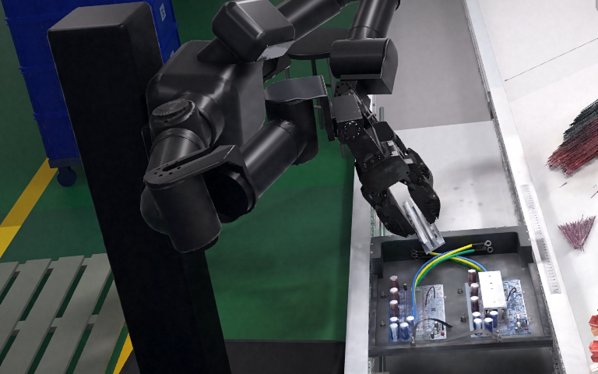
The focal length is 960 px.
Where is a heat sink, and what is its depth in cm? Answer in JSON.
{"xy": [494, 284], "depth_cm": 164.2}
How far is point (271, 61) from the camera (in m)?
2.04
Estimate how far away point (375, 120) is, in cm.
179.2
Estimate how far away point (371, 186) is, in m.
1.58
